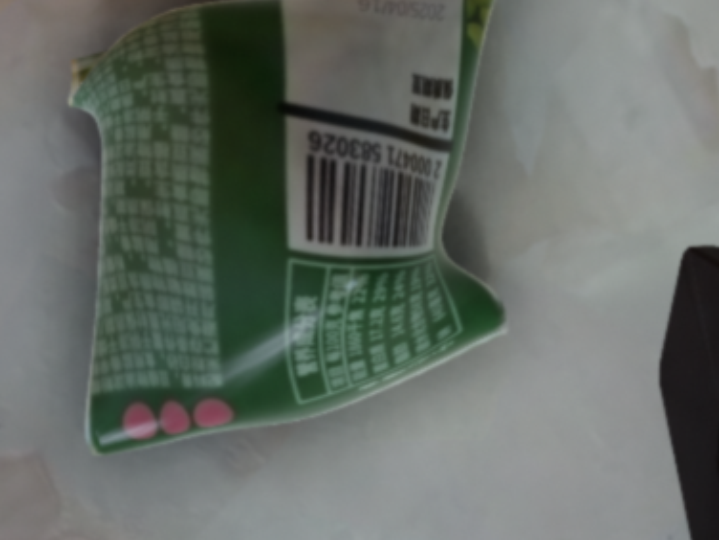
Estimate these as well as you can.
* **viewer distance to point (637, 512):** 193 millimeters
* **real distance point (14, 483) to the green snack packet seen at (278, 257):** 64 millimeters
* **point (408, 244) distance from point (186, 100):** 32 millimeters
